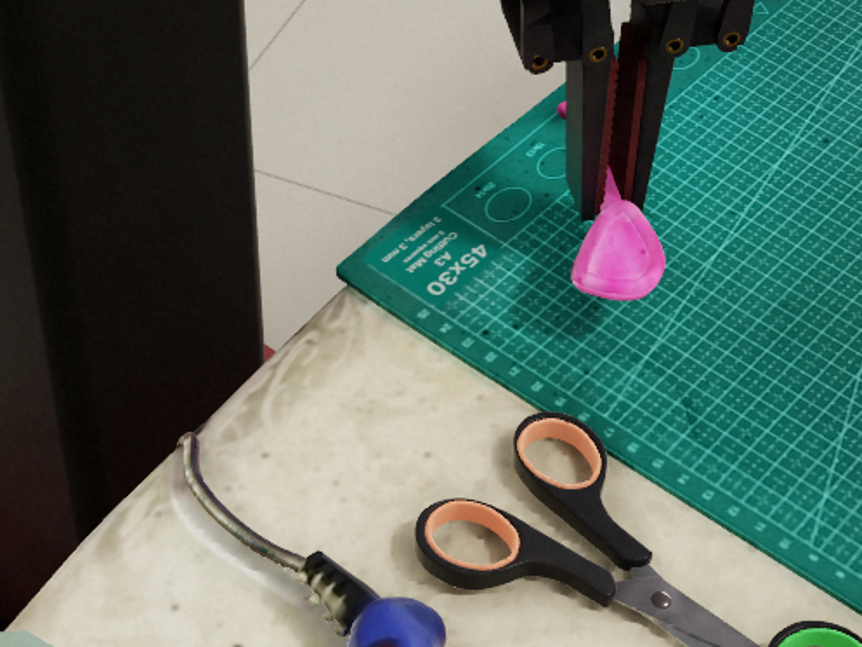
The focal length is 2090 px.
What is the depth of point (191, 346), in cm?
122.8
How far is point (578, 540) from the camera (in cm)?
66.3
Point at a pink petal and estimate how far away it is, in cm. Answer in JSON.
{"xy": [632, 271], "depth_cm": 70.6}
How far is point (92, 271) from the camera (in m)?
1.111
